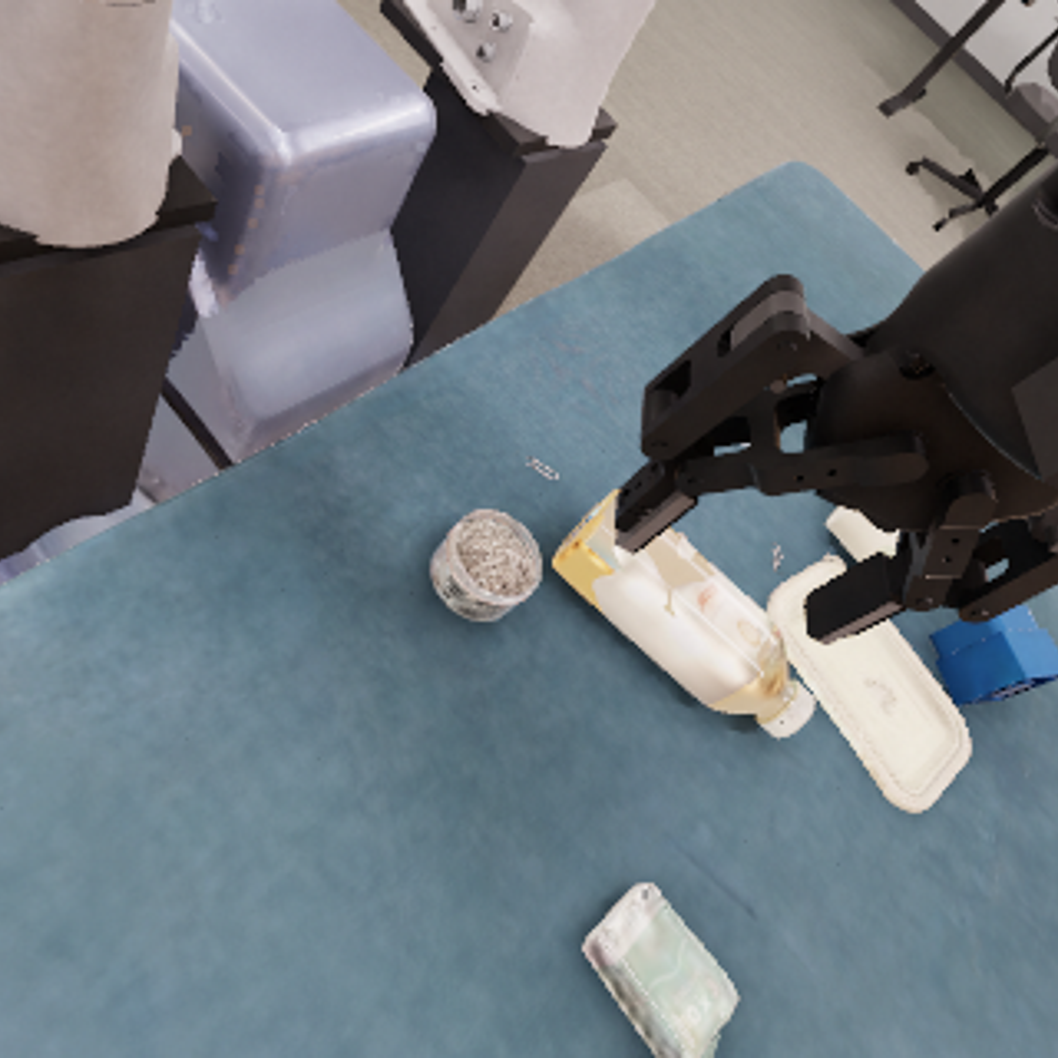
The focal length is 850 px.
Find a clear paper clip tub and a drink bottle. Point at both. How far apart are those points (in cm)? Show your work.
Clear paper clip tub: at (457, 590), depth ~ 48.9 cm
Drink bottle: at (722, 676), depth ~ 51.8 cm
Difference across the image ~ 16.9 cm
Depth difference = 51.8 - 48.9 = 2.9 cm
Straight-line distance = sqrt(difference across the image**2 + depth difference**2) = sqrt(16.9**2 + 2.9**2) = 17.1 cm
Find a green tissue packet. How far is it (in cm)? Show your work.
Location: (643, 950)
Edges: (622, 1008), (705, 949)
Span in the image = sqrt((705 - 622)**2 + (1008 - 949)**2) = 102 px
Real span ~ 5.4 cm
Distance from the camera = focal length * real span / span in the image = 850 * 5.4 / 102 = 45.0 cm
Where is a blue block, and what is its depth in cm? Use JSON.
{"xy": [996, 646], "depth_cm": 65.0}
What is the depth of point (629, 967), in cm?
41.9
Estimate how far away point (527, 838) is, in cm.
45.3
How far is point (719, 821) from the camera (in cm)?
51.5
